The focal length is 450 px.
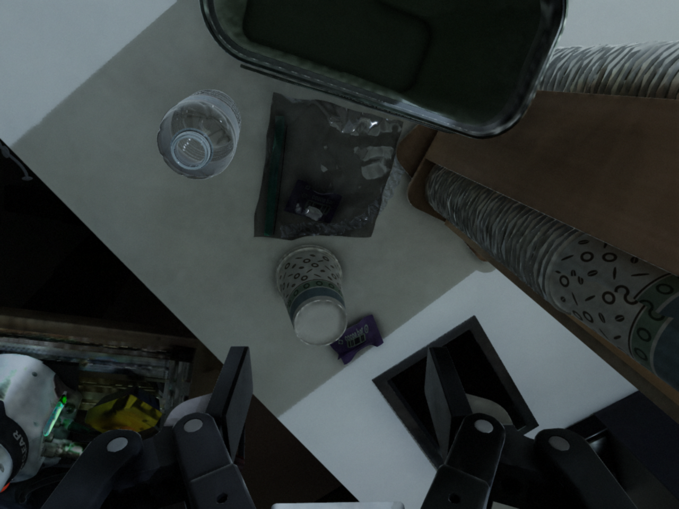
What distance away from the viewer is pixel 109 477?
0.11 m

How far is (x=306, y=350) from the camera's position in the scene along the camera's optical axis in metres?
0.65

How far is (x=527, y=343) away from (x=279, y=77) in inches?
23.08

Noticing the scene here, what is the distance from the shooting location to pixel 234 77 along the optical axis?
0.49 meters

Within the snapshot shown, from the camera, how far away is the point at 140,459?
122 mm

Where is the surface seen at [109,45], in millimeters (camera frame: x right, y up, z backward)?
(-238, 216, -461)

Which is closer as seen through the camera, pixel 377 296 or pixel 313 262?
pixel 313 262

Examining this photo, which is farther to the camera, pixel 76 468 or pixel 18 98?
pixel 18 98

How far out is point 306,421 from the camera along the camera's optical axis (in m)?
0.70

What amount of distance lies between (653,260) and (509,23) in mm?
238

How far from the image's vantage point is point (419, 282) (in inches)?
25.13

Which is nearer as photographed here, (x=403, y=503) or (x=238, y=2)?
(x=238, y=2)

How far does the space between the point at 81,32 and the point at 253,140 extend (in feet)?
0.65

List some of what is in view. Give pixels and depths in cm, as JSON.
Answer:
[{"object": "purple packet", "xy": [349, 345], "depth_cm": 63.7}, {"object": "clear plastic water bottle", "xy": [198, 151], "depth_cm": 47.0}, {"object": "clear plastic bag", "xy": [328, 190], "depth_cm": 53.5}, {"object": "paper cup", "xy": [628, 315], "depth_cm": 25.4}]

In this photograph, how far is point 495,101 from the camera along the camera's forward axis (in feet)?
1.21

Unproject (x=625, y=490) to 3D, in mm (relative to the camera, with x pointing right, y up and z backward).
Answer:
(539, -445, -841)

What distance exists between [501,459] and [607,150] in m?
0.24

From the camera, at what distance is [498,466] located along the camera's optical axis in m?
0.12
